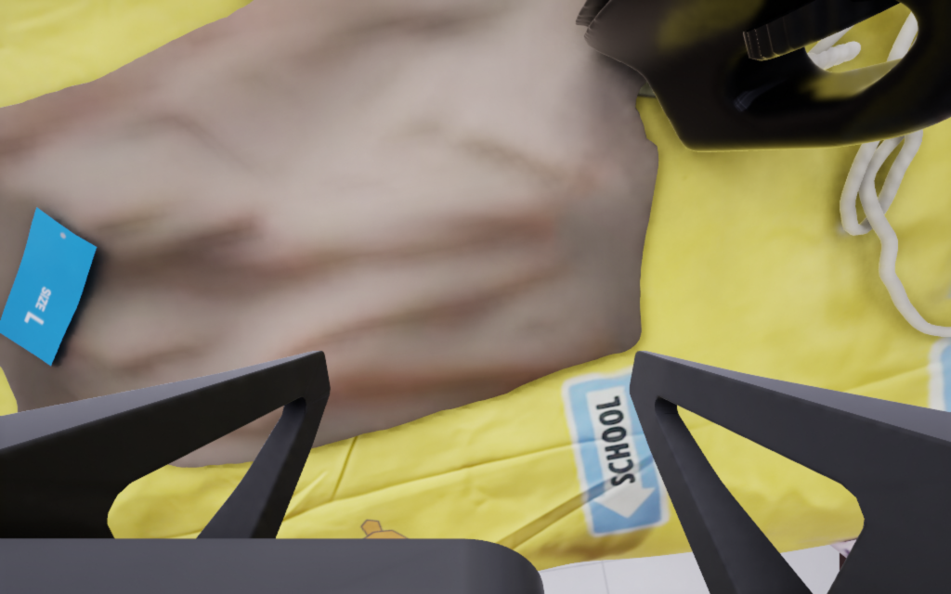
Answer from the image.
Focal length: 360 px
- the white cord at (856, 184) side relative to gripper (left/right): Right.
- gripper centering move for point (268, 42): Left 120 mm, up 120 mm.
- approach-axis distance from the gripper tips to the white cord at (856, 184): 125 mm.
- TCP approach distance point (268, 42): 155 mm.
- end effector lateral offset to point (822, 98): Right 125 mm.
